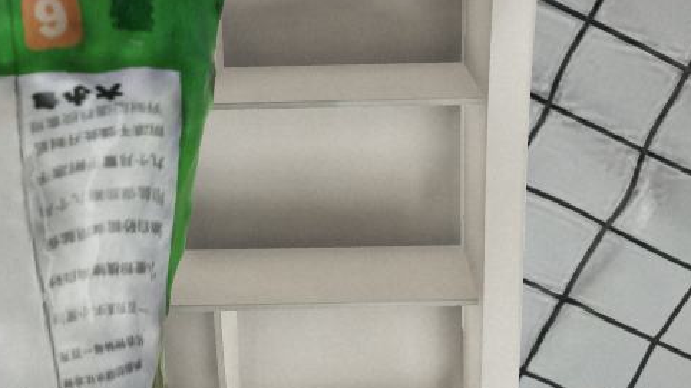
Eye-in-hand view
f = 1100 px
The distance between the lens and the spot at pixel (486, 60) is eight inches.
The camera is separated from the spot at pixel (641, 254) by nineteen inches.
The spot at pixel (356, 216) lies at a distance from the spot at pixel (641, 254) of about nine inches.
